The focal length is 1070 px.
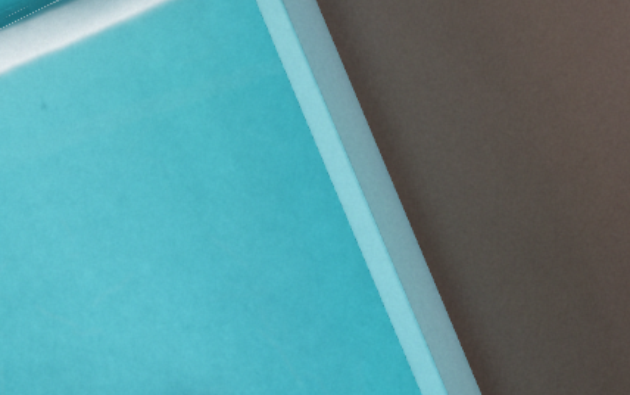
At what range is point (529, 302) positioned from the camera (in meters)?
0.296

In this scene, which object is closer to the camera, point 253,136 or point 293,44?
point 293,44

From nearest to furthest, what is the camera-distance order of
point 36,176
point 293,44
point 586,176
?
point 293,44 < point 586,176 < point 36,176

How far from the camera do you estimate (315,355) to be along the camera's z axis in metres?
0.303

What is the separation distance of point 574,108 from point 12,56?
15.7 cm

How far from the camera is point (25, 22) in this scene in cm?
30.4

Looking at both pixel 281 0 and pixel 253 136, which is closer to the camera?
pixel 281 0

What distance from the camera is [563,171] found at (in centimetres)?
28.9

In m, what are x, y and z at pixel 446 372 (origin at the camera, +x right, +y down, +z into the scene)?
(0.027, 0.035, 0.216)

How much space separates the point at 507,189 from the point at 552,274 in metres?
0.027

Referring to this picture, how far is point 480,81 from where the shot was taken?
0.290m

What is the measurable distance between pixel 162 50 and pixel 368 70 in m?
0.057

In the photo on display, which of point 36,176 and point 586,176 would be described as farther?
point 36,176

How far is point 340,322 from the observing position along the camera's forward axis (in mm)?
301

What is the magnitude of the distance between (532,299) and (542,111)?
5.2cm

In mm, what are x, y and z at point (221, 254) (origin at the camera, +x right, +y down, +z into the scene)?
(-26, 16, 304)

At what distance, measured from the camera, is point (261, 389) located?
30.7cm

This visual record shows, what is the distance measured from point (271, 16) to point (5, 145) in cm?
14.4

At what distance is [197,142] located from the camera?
11.81 inches

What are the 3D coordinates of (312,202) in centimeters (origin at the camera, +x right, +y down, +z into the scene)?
(-0.1, 0.1, 29.7)

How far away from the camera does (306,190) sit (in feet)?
0.974

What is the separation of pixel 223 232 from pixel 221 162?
0.020 m

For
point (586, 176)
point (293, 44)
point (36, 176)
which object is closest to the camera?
point (293, 44)
